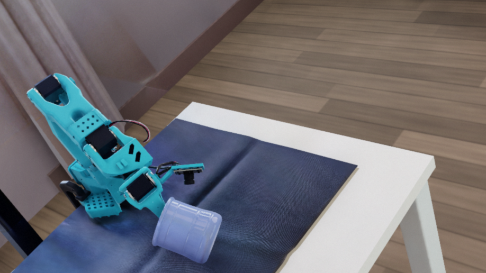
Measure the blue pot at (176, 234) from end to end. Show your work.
True span ≈ 7.6 cm
Edge pixels: (158, 219), (214, 240)
Span in pixels = √((214 − 158)² + (240 − 219)²) = 60 px
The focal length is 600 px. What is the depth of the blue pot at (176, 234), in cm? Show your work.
Distance from the camera = focal length × true span / span in pixels = 600 × 7.6 / 60 = 76.0 cm
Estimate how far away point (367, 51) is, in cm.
242.3
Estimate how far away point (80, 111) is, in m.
0.84
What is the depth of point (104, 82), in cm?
246.5
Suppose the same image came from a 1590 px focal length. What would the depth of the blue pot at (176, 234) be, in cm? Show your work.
Distance from the camera = focal length × true span / span in pixels = 1590 × 7.6 / 60 = 201.4 cm
